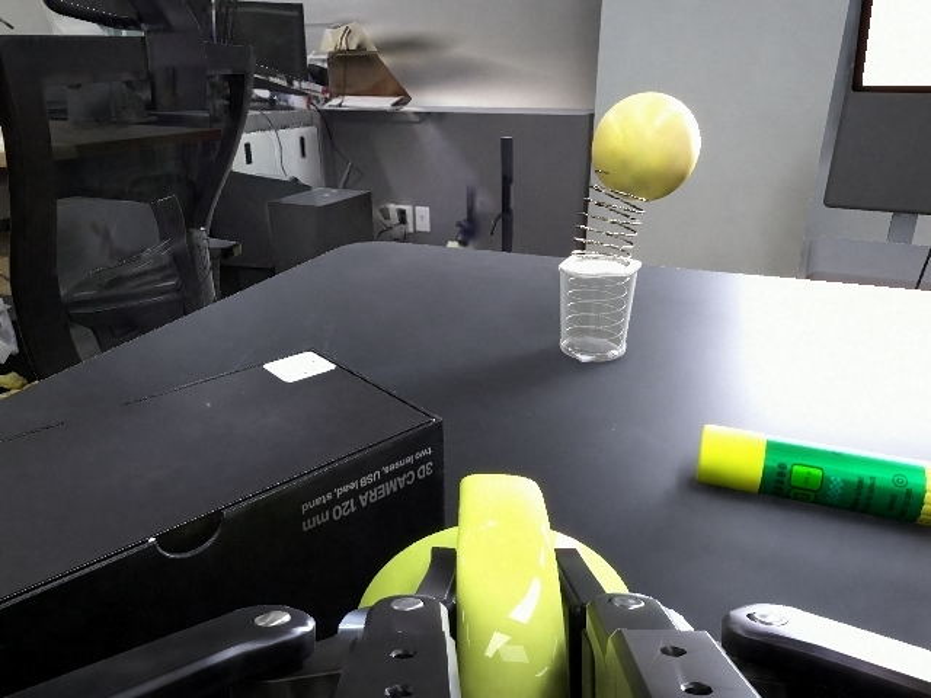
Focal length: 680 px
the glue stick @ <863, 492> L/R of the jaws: right
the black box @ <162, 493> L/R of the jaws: left
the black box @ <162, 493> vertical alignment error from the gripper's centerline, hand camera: up by 0.01 metres
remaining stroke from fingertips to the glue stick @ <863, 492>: 0.17 metres
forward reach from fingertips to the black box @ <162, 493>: 0.07 metres
